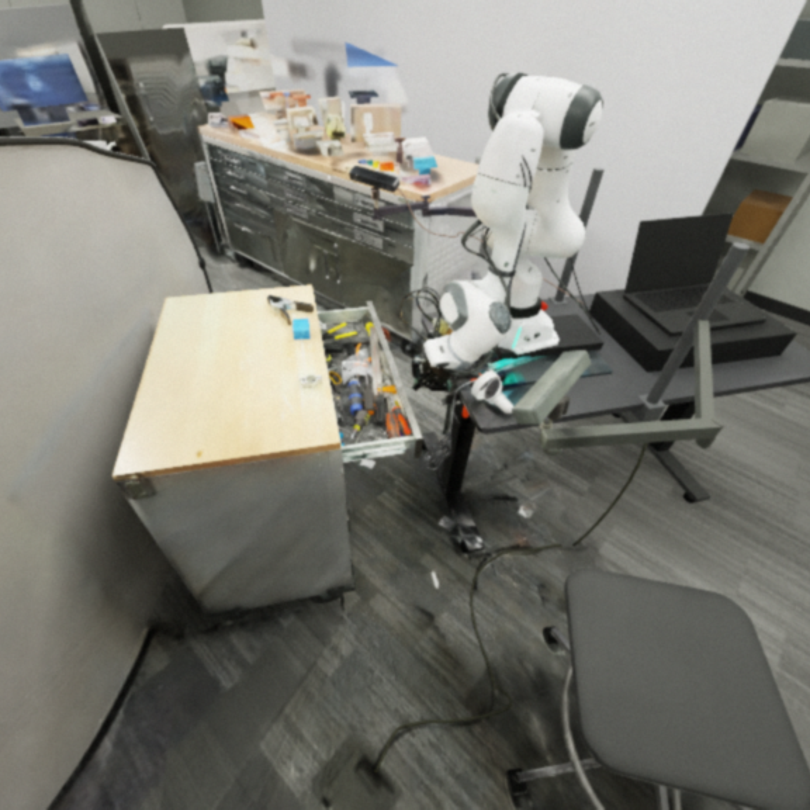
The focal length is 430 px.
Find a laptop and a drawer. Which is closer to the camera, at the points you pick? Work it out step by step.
Laptop: pixel (678, 272), depth ≈ 149.6 cm
Drawer: pixel (371, 452), depth ≈ 104.4 cm
Compare the depths: 104.4 < 149.6
Closer: drawer
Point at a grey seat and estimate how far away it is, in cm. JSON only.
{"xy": [647, 679], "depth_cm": 95.8}
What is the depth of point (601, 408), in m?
1.226
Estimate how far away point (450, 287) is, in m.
0.971
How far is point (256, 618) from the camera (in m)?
1.511
